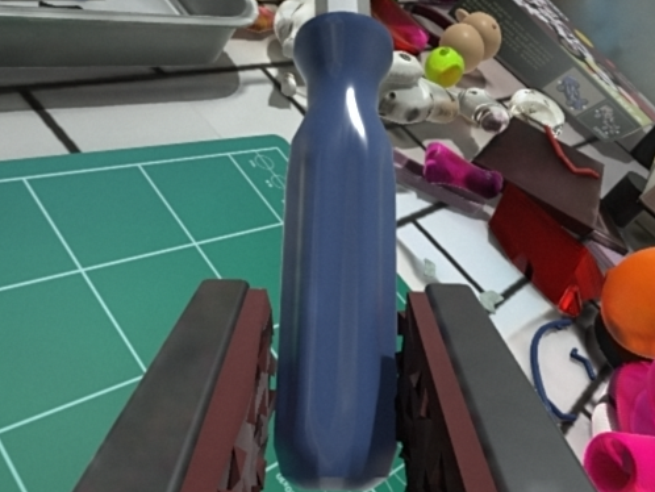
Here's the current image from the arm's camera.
Compute the depth of the spot at (618, 98) in camera coordinates.
Looks like 58.4 centimeters.
does the toy kit box located at (539, 53) sit further than 100 centimeters away from the lens
no
Tell me the distance between the camera and the blue handled screwdriver located at (350, 167).
Close to 7.6 centimeters.
Tell me: the spot at (347, 15) or the spot at (220, 342), which is nearer the camera?
That's the spot at (220, 342).
Give me the range from the camera to the spot at (388, 249).
Roughly 7.7 centimeters from the viewpoint.
What's the camera's distance to the spot at (290, 44)?
Its depth is about 36.4 centimeters.
Tell me the distance from the viewpoint to the spot at (332, 75).
The spot at (332, 75) sits about 8.2 centimeters away.
Checking: how far is the spot at (645, 334) from my camera right now?
Looks like 31.3 centimeters.
